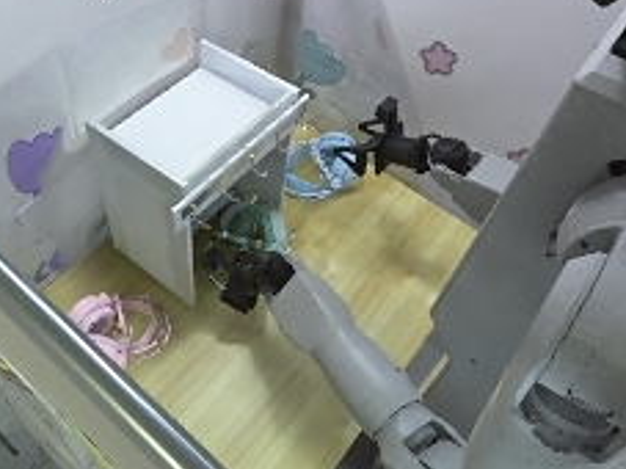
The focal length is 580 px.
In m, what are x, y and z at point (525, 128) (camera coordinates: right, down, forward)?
(0.414, -0.217, 1.246)

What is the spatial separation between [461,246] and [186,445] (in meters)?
1.312

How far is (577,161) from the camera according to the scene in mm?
569

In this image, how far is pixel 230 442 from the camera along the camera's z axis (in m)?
1.077

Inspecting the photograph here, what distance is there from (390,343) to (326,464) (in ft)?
0.961

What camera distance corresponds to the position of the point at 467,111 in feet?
4.295

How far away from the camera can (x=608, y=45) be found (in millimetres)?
550

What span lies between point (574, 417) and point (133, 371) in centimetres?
83.7

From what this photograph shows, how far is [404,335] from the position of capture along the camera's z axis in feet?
4.183

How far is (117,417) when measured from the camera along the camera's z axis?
19.2cm

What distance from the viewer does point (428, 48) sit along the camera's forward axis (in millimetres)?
1254

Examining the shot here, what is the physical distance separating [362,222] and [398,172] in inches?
8.59

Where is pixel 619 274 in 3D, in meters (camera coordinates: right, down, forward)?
(0.227, 0.030, 0.482)

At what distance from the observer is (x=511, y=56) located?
1.170 meters
